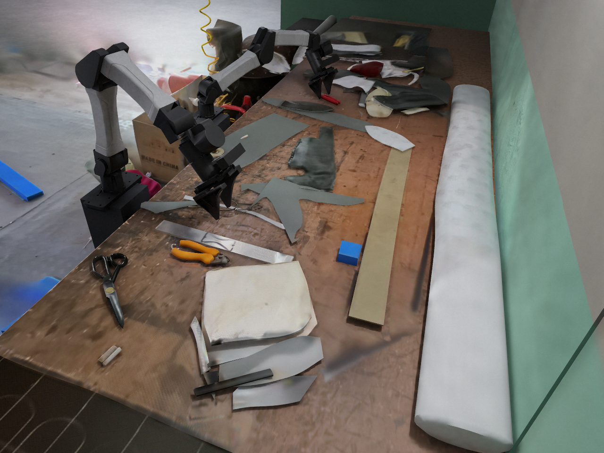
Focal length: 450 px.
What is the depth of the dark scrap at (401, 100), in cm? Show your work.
Actual size ≈ 27.2 cm
Opposite edges: (379, 102), (437, 97)
Size in the image = √((437 − 379)² + (102 − 97)²) = 58 px
Distance from the camera = focal length × actual size / size in the image = 450 × 27.2 / 58 = 211.0 cm
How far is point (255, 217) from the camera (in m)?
1.31
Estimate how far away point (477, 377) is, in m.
0.83
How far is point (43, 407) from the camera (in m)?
0.81
